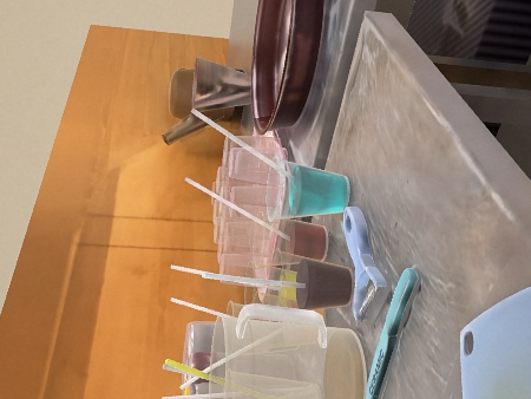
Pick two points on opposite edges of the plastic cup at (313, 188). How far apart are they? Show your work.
True span ≈ 10.1 cm
Endpoints: (266, 188), (349, 188)
Span in the image = 349 - 266 = 83 px
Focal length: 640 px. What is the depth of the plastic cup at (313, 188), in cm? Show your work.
Depth = focal length * true span / span in the image = 640 * 10.1 / 83 = 77.9 cm
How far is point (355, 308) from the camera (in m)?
0.638
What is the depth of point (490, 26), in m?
1.011
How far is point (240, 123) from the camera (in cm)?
161.1
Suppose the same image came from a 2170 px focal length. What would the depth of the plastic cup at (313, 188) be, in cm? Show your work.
Depth = focal length * true span / span in the image = 2170 * 10.1 / 83 = 264.1 cm
